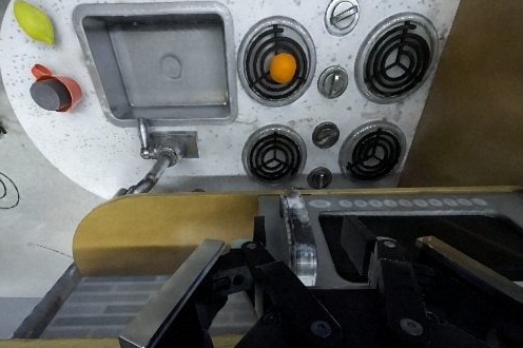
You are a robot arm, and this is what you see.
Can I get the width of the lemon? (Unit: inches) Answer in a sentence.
The width of the lemon is 1.6 inches.
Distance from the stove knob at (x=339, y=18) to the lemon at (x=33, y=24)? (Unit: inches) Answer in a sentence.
The real-world distance between the lemon at (x=33, y=24) and the stove knob at (x=339, y=18) is approximately 17.9 inches.
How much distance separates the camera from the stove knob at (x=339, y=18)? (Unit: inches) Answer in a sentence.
The z-distance from the camera to the stove knob at (x=339, y=18) is 15.1 inches.
